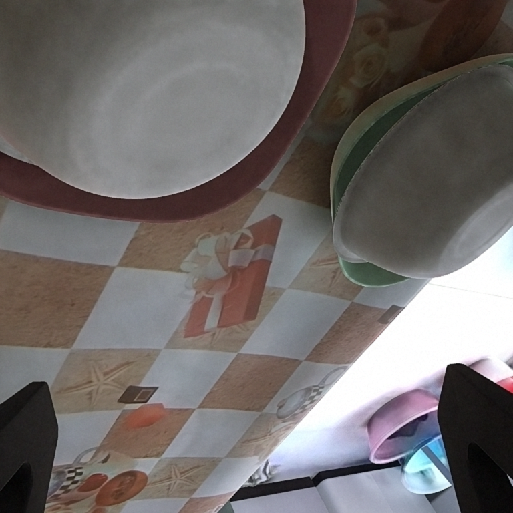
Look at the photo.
Do I correct left or right to get aligned with the point at (32, 176)?
A: right
B: left
-> B: left
in my own camera frame should I move up or down so I'm pointing straight at the point at (95, 9)
A: down
B: up
-> B: up
To point the jaws dead-on at the point at (51, 155), how much should they move horizontally and vertically in the gripper frame?
A: left: 5.8 cm, up: 2.0 cm
B: right: 5.8 cm, down: 2.0 cm
C: right: 5.8 cm, up: 2.0 cm
D: left: 5.8 cm, down: 2.0 cm
-> A: left: 5.8 cm, up: 2.0 cm
Left/right offset of the white bowl @ (443, 175) with respect to the end effector?
A: right: 9.5 cm
B: left: 9.5 cm
-> A: right: 9.5 cm
Along the approach axis, how far is the point at (51, 155) ahead of the jaws?
A: 18.0 cm
B: 12.3 cm
C: 8.4 cm
-> C: 8.4 cm
teleop check: sideways distance from claw to the point at (95, 9)?
A: left: 3.6 cm
B: right: 3.6 cm
-> A: left: 3.6 cm
